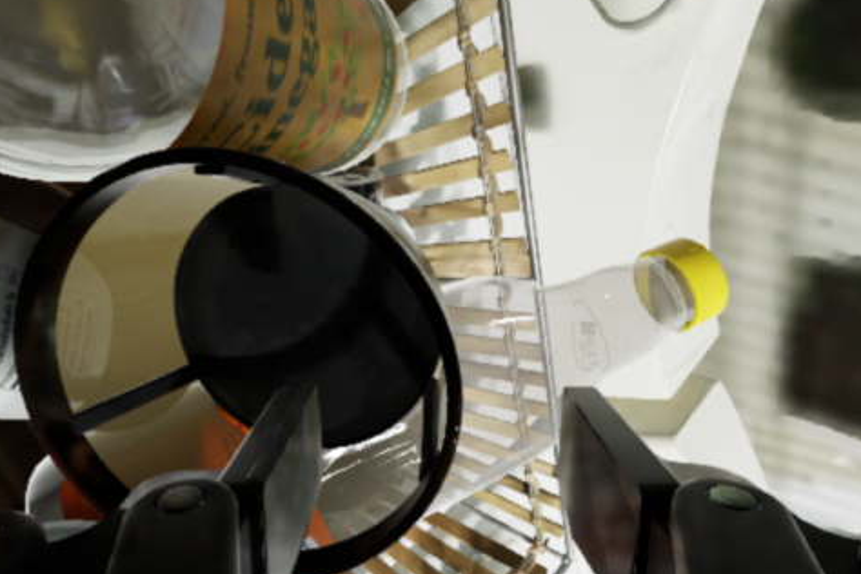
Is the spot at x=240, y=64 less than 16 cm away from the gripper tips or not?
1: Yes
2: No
1

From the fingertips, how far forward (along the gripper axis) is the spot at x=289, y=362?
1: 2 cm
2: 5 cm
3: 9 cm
2

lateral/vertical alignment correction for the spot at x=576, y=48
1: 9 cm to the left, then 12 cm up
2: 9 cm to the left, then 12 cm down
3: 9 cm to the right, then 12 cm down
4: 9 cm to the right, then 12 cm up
4

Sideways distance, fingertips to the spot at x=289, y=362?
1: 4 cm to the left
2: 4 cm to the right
1

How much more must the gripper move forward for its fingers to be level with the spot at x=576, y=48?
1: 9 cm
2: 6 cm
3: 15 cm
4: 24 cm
4

